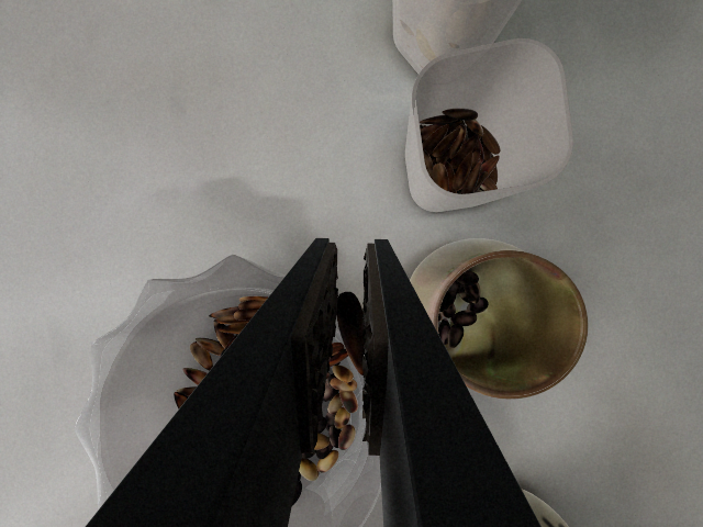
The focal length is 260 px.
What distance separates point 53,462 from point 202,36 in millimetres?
342

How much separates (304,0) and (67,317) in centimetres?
28.9

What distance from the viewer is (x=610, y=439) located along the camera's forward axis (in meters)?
0.169

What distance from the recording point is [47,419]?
0.670 ft

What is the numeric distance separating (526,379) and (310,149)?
183 mm

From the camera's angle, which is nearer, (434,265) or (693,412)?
(434,265)

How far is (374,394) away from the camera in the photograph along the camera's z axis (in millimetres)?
38

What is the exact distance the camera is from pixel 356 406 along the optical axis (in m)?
0.162

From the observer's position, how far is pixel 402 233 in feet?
0.580

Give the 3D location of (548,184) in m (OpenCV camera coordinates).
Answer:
(0.127, -0.050, 0.168)

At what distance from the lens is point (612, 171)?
0.165 metres

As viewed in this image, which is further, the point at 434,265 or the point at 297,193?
the point at 297,193

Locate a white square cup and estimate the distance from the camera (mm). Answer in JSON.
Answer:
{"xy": [533, 132], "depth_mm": 129}

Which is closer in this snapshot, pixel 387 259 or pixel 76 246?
pixel 387 259

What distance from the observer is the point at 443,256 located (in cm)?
13.7

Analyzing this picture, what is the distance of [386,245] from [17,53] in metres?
0.329

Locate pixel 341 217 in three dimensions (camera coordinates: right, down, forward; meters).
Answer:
(-0.007, -0.031, 0.180)

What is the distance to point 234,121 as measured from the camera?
0.185 metres
